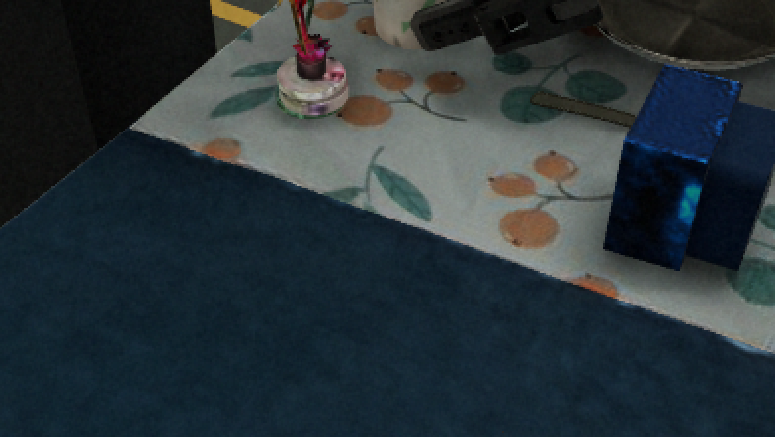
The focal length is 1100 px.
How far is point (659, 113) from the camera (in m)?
0.476
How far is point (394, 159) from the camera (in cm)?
55.7
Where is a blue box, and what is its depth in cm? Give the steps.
Position in the image: (683, 206)
Edges: (663, 266), (723, 79)
Span in pixels = √((723 - 663)² + (266 - 79)²) = 196 px
Real span ≈ 8.7 cm
Distance from the camera = focal length × real span / span in pixels = 1100 × 8.7 / 196 = 48.8 cm
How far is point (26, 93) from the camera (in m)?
0.768
